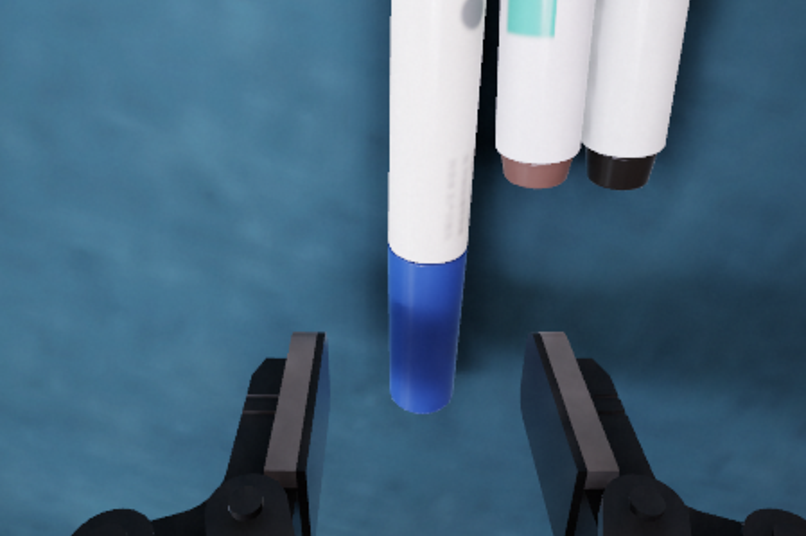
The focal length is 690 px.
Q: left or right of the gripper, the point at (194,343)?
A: left
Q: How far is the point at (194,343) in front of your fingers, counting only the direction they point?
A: roughly 1.1in
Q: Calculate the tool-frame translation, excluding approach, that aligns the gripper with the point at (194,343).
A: 2.2in to the left / 0.5in down
